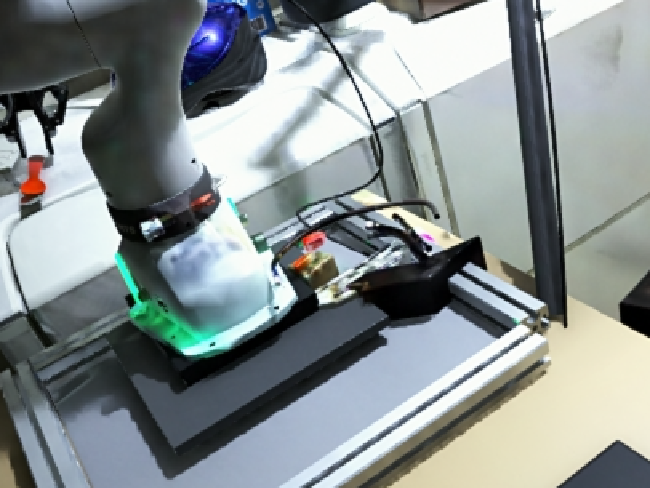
Prompt: Which one is less deep in the scene, the spot at (x=148, y=340) or the spot at (x=112, y=474)?
Response: The nearer one is the spot at (x=112, y=474).

Prompt: Which one is less deep in the scene, the spot at (x=200, y=164) or the spot at (x=264, y=34)?
Response: The nearer one is the spot at (x=200, y=164).

Prompt: Which one is less deep in the scene, the spot at (x=585, y=144) or the spot at (x=168, y=466)?
Response: The nearer one is the spot at (x=168, y=466).

Prompt: How far from the camera would you say the spot at (x=218, y=132) is?
Response: The spot at (x=218, y=132) sits about 48.0 inches away.

Prompt: Please estimate how far the spot at (x=148, y=340) lies from the spot at (x=585, y=144).
Response: Roughly 38.0 inches.

Prompt: What's the straight distance from the spot at (x=264, y=34) over to the spot at (x=218, y=132)?
Response: Somewhere around 15.6 inches.

